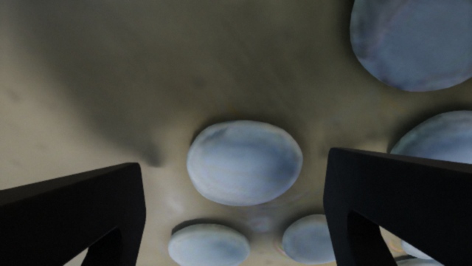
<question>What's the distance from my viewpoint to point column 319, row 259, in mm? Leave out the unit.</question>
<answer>105</answer>
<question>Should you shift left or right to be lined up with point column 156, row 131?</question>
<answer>left</answer>
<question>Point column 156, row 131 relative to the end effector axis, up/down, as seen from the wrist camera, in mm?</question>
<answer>10 up</answer>
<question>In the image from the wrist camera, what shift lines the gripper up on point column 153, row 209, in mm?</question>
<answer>24 left, then 20 down</answer>
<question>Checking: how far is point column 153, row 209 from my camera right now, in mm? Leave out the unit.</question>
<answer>95</answer>
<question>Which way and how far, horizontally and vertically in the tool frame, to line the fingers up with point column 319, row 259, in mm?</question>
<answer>28 right, then 41 down</answer>
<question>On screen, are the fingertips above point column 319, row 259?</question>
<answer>yes</answer>
